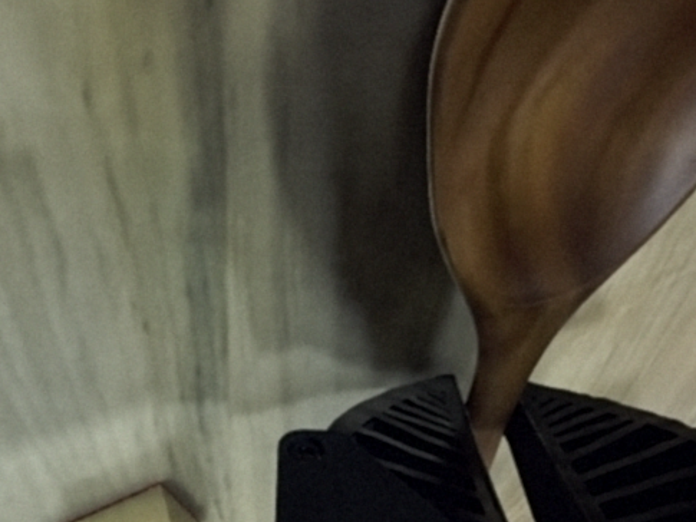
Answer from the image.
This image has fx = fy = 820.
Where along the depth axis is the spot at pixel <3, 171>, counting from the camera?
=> Roughly 12.3 centimeters.
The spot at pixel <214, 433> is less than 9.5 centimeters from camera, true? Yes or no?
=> no
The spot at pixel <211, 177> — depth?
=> Its depth is about 13.9 centimeters.
